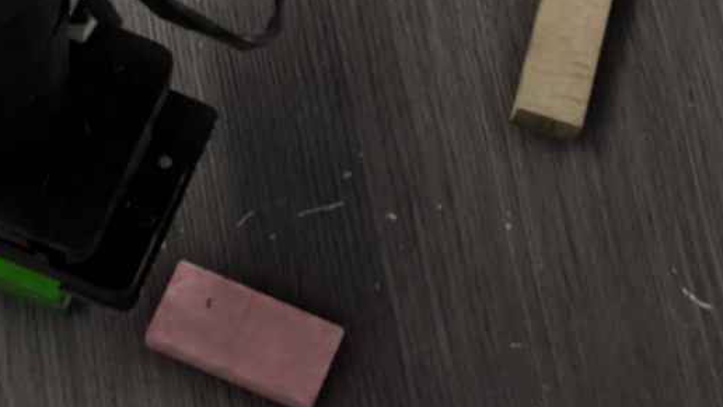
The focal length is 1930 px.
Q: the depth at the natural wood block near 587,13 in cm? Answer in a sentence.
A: Along the camera's viewing axis, the natural wood block near 587,13 is 70.1 cm out.
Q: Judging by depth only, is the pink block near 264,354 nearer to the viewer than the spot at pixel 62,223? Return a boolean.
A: false
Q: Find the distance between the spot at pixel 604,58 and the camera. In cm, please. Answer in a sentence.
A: Looking through the camera, the spot at pixel 604,58 is about 71.2 cm away.
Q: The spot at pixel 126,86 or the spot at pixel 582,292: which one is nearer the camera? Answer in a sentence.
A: Between the spot at pixel 126,86 and the spot at pixel 582,292, the one more in the foreground is the spot at pixel 126,86.
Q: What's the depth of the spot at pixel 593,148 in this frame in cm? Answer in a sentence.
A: The camera sees the spot at pixel 593,148 at a depth of 69.8 cm.
